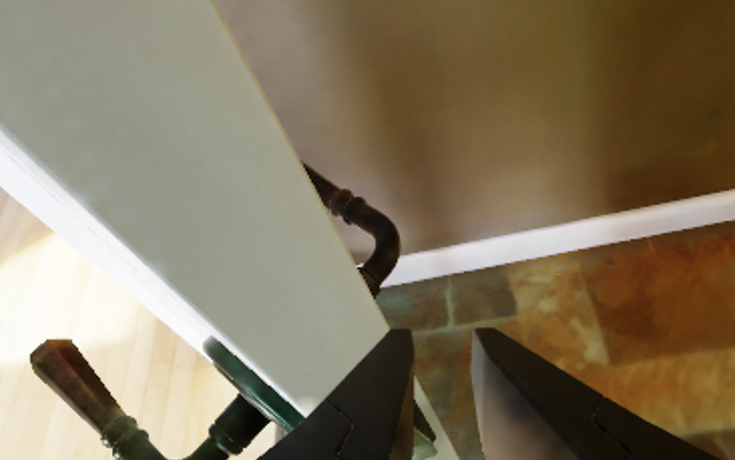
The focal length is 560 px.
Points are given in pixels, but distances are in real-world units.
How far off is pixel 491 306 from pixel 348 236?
370 mm

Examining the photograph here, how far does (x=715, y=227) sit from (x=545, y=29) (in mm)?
707

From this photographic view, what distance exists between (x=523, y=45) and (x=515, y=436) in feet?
2.977

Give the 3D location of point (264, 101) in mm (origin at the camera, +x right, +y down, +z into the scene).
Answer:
(-17, -22, 98)

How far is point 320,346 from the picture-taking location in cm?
14.1

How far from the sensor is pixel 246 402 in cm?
22.3

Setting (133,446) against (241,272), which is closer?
(241,272)

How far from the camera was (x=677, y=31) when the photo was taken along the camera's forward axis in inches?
34.65

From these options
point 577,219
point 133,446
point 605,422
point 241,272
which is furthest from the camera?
point 577,219

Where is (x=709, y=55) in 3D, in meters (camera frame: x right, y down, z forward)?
(0.572, -0.288, 0.915)

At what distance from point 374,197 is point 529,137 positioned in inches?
12.91

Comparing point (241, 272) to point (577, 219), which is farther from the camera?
point (577, 219)

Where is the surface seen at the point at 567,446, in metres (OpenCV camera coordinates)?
(0.023, 0.025, 0.060)

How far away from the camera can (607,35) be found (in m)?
0.884

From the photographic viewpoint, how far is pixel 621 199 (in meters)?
1.185

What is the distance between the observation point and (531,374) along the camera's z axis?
3.15 inches

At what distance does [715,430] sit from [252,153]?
3.861 ft

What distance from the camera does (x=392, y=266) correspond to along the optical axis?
0.253 m

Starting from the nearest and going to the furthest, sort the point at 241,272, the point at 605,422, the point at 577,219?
the point at 605,422
the point at 241,272
the point at 577,219

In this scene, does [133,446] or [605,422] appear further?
[133,446]

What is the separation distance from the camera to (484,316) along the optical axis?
126.6cm

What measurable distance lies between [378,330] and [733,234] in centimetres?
134.3

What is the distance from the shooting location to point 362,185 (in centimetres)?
112.9
